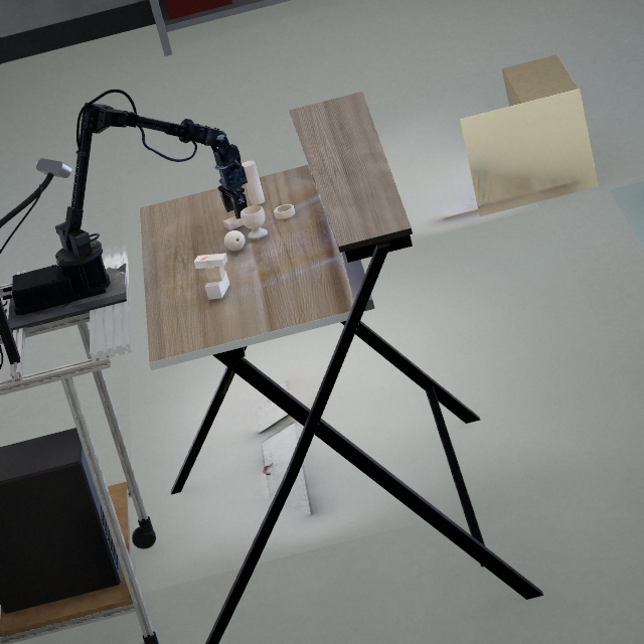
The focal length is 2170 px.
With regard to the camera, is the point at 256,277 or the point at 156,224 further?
the point at 156,224

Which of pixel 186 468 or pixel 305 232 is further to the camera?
pixel 186 468

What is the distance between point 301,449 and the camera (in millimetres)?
4163

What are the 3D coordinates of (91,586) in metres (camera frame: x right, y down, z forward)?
(-0.474, 0.542, 4.450)

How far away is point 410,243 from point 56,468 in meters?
0.875

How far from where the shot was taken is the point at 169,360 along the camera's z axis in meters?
4.081

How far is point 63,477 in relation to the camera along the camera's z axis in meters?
4.341

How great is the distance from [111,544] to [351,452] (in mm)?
587

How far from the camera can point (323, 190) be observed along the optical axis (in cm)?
428.1

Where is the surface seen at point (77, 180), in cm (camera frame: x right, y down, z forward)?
(-48.9, -28.3, 435.0)

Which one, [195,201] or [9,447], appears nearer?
[9,447]

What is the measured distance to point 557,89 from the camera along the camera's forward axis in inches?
237.84

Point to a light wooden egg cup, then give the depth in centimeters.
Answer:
(257, 212), 446.4 centimeters

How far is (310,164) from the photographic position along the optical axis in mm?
4423

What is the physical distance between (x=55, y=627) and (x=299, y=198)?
1.036m

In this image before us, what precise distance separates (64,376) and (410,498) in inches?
28.11

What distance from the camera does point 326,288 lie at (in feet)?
13.759

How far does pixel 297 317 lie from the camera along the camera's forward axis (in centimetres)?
410.7
